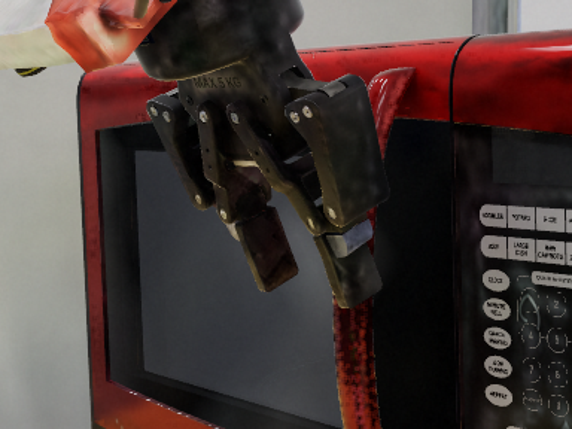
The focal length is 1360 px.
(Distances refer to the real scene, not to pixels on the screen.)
distance from the spot at pixel (536, 160) to the spot at pixel (219, 81) is roughly 143 mm
Between the spot at pixel (58, 6) and the spot at pixel (170, 29), the more distant from the lens is the spot at pixel (170, 29).
Looking through the camera, the spot at pixel (219, 81) is about 594 mm away.
Of the spot at pixel (526, 398) and the spot at pixel (131, 395), the one sitting further away is the spot at pixel (131, 395).
Seen from the camera, the spot at pixel (556, 221) lies at a depth of 587 mm.
From the viewpoint of this photo, the spot at pixel (536, 160) is 593 mm away.
Straight-line distance, the spot at pixel (58, 6) to the spot at pixel (556, 221): 235 mm.
